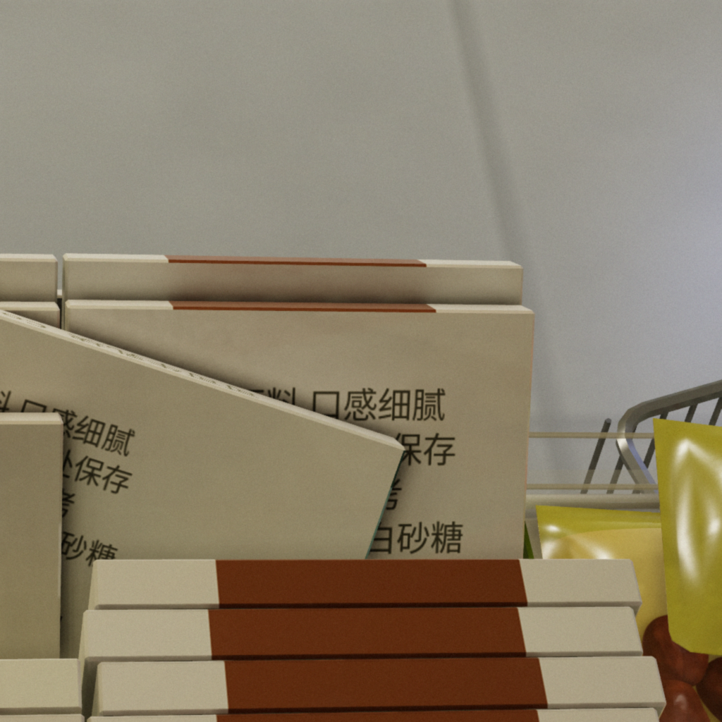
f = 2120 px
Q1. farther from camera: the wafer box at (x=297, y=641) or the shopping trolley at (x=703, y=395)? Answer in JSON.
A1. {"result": "shopping trolley"}

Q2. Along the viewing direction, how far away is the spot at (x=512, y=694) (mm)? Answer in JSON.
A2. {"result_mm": 371}

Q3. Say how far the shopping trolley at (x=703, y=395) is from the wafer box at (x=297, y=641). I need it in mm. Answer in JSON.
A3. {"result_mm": 878}

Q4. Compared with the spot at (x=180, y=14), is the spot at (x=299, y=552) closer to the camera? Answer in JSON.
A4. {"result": true}

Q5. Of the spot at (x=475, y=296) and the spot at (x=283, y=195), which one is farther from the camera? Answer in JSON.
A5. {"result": "spot at (x=283, y=195)"}

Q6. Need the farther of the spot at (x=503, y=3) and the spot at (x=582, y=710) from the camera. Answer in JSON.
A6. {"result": "spot at (x=503, y=3)"}

